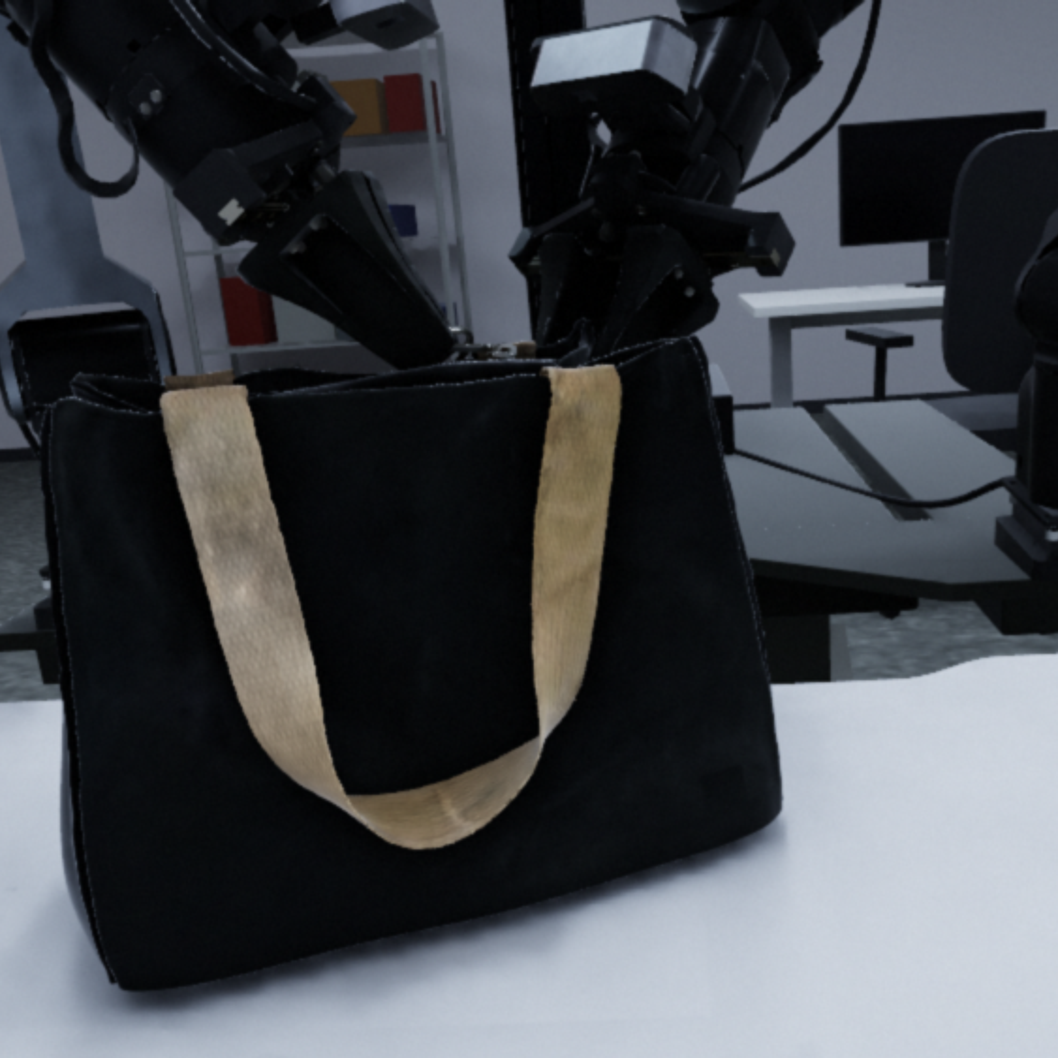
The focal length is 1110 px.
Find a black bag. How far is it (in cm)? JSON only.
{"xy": [389, 577], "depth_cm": 38.7}
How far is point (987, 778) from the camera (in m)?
0.465
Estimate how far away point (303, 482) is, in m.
0.374
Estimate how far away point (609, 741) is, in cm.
39.6
